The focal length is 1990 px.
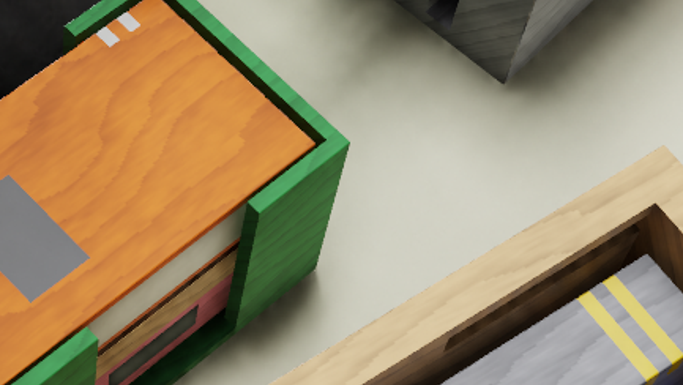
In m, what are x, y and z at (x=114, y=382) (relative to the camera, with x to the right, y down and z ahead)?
(-0.041, 0.034, 0.355)

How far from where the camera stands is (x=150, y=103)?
0.34 meters

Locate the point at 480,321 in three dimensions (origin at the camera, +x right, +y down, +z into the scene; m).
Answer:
(0.020, 0.019, 0.290)

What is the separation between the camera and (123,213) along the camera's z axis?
33.3 cm

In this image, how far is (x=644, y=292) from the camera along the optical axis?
0.30m

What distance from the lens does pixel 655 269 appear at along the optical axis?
30.0cm

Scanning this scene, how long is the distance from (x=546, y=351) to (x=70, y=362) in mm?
77

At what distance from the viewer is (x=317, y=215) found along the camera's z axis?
1.180ft

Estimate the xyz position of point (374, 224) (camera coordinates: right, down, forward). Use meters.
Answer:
(0.006, 0.006, 0.391)

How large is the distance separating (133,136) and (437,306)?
8.2 cm

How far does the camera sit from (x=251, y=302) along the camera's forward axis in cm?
36.7

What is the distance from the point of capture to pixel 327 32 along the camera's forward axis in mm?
413

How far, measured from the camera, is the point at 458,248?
391 millimetres

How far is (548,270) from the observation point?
0.29m
